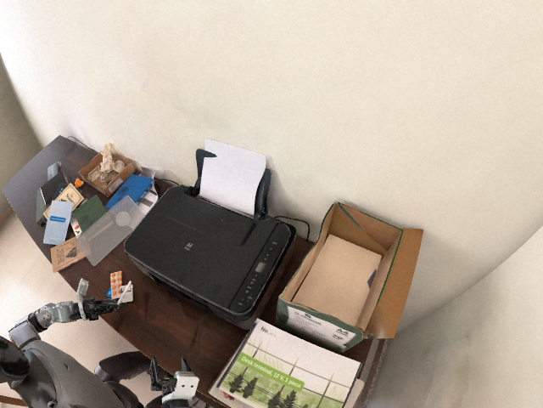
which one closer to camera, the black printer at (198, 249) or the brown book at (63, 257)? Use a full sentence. Of the black printer at (198, 249) and the brown book at (63, 257), the one in front from the camera's view is the black printer.
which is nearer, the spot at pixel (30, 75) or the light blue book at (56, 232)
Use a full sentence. Of the spot at pixel (30, 75) and the light blue book at (56, 232), nearest the camera position is the light blue book at (56, 232).
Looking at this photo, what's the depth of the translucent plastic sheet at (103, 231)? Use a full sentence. The translucent plastic sheet at (103, 231) has a depth from the camera of 85.3 cm.
